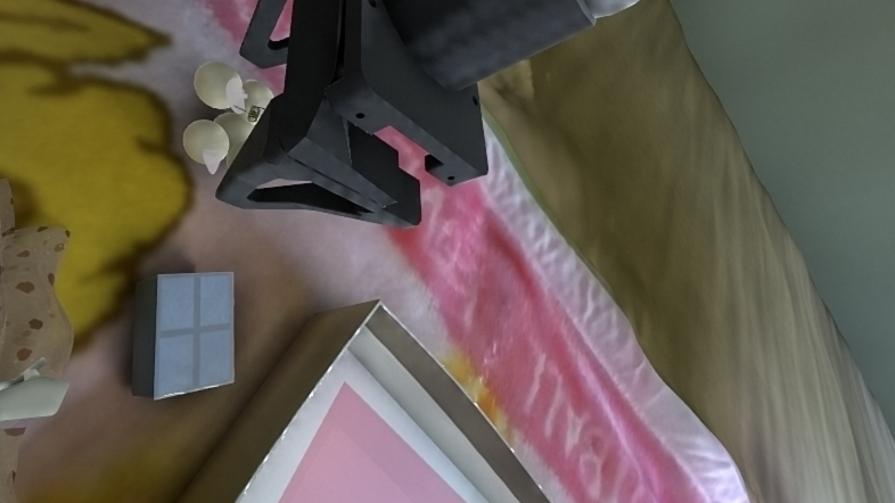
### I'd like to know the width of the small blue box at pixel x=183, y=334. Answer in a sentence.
It's about 3.4 cm across.

